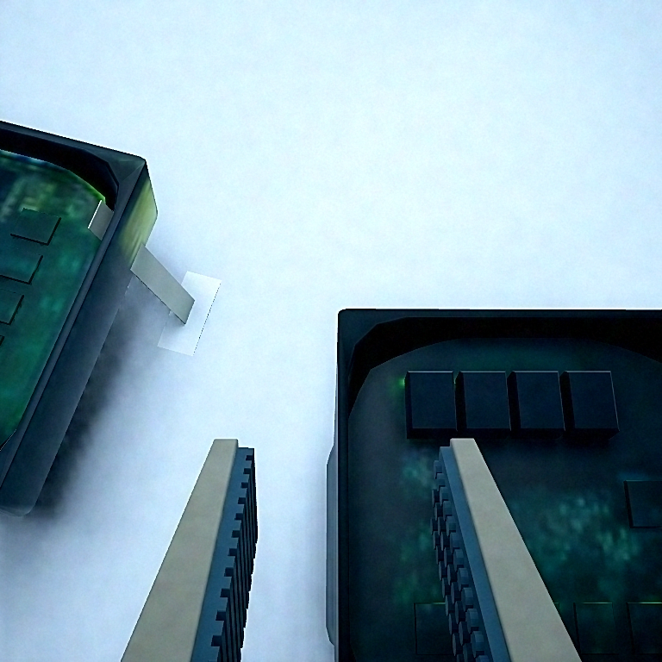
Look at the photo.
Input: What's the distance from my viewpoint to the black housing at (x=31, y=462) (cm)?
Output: I'd say 17.2 cm.
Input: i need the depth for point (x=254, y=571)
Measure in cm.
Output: 20.2 cm from the camera.
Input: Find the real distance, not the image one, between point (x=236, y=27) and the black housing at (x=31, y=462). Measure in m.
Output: 0.169 m or so.
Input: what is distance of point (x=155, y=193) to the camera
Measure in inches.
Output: 9.6 in or so.
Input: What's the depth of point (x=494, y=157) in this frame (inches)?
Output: Approximately 9.8 in.
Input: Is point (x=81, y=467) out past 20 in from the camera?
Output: No.
